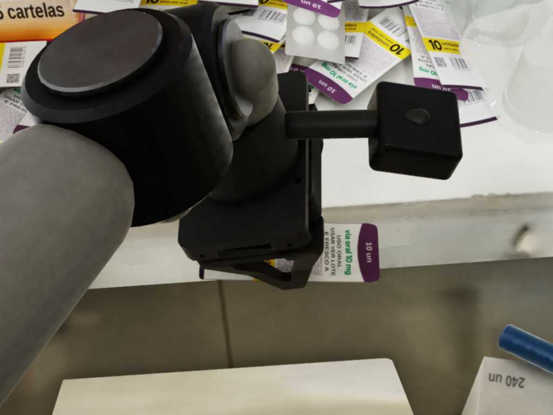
viewer distance to the feather duster seen at (x=525, y=342) ... 25.3 inches
farther from camera (the spot at pixel (x=66, y=273) vs the loose blister pack seen at (x=308, y=38)) ... the loose blister pack seen at (x=308, y=38)
the spot at pixel (x=392, y=319) distance from lens ... 30.8 inches
the spot at pixel (x=141, y=145)-the spot at pixel (x=380, y=298) closer to camera ... the spot at pixel (x=141, y=145)
shallower of the spot at pixel (x=71, y=165) and the spot at pixel (x=394, y=89) ... the spot at pixel (x=71, y=165)
